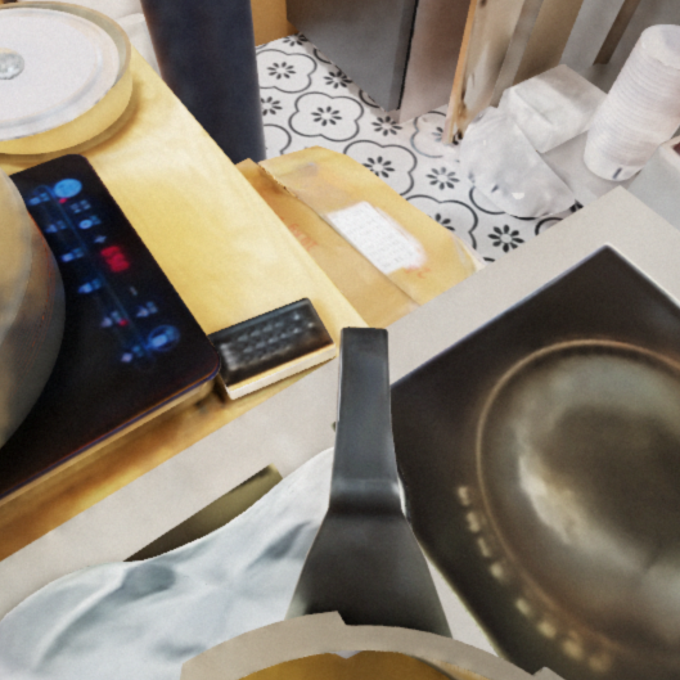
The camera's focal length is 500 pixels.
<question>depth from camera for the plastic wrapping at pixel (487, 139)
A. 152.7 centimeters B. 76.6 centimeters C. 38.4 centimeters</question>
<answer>A.</answer>
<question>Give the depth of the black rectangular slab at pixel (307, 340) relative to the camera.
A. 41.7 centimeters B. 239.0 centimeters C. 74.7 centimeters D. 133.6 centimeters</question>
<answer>A.</answer>
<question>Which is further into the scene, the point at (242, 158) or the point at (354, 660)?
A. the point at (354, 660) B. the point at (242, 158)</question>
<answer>B.</answer>
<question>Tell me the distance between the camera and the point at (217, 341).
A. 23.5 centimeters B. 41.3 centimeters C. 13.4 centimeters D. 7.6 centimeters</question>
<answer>B.</answer>
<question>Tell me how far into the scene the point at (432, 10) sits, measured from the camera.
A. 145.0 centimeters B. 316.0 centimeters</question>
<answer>A.</answer>
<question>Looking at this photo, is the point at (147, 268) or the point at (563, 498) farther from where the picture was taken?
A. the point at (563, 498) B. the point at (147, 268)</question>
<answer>B.</answer>
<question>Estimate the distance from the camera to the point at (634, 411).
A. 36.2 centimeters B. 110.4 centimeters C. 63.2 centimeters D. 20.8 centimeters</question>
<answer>A.</answer>
